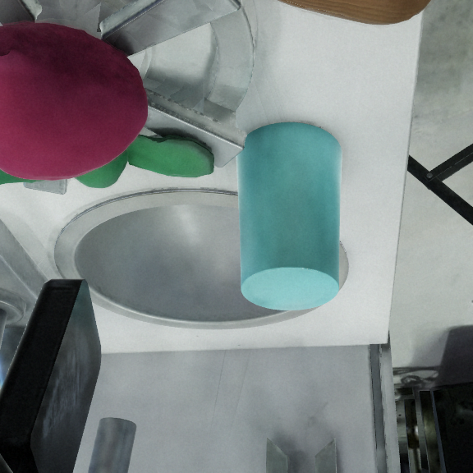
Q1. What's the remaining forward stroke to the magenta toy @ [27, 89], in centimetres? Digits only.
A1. 6.3

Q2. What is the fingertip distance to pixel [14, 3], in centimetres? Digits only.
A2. 13.8

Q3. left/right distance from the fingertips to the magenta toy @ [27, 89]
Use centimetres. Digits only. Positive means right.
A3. -7.3

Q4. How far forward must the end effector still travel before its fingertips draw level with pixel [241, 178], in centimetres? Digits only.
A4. 14.8

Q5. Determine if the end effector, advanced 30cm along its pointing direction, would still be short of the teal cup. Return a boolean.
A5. False

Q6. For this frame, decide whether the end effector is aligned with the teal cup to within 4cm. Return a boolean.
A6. False

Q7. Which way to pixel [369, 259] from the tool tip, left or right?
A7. right

